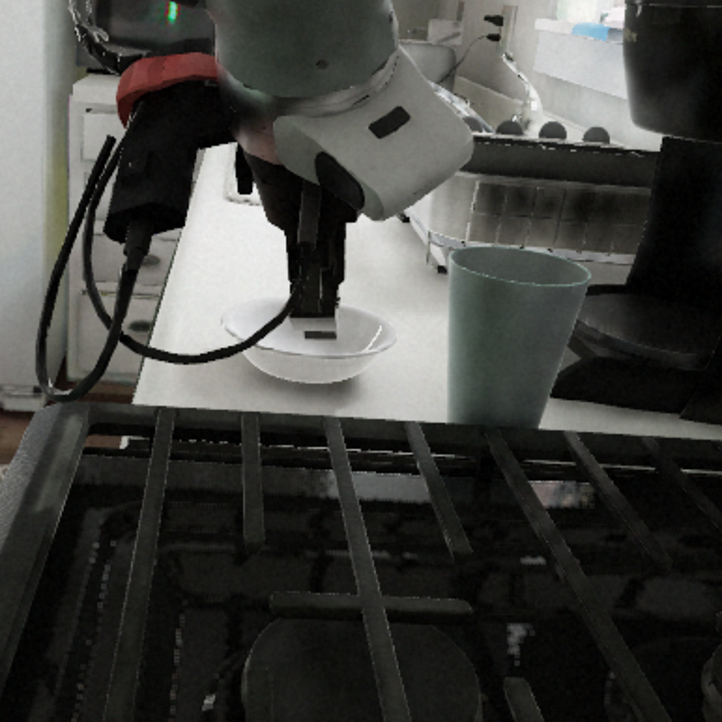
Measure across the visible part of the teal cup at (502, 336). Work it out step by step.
Physical span ≈ 7.5 cm
Edge pixels: (447, 333), (568, 340)
Span in the image = √((568 - 447)² + (340 - 333)²) = 121 px
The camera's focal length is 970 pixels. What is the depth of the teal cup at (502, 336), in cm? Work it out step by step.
Depth = focal length · physical span / span in the image = 970 · 7.5 / 121 = 60.1 cm
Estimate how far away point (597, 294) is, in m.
0.868
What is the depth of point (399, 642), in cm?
45.1
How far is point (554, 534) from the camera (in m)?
0.493
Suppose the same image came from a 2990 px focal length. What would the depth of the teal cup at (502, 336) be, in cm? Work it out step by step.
Depth = focal length · physical span / span in the image = 2990 · 7.5 / 121 = 185.3 cm
